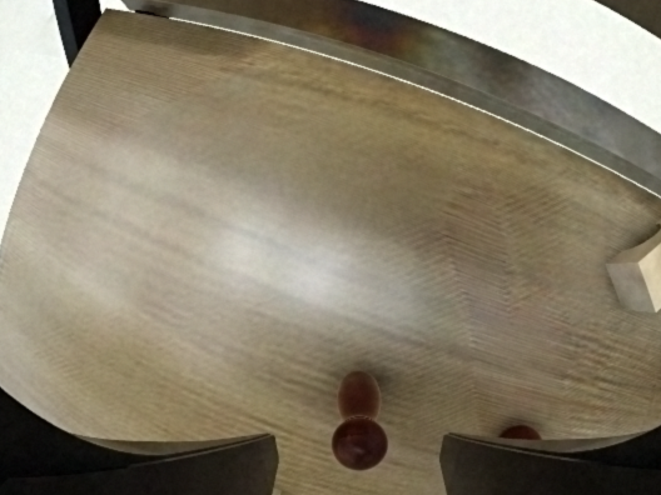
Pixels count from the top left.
The distance from the camera to the spot at pixel (344, 340) is 17.7 cm.
Measured from the camera, the light wooden arch block at (652, 274) is 13.9 cm away.
The direct distance between the light wooden arch block at (652, 274) and the spot at pixel (344, 340) works out to 15.5 cm.
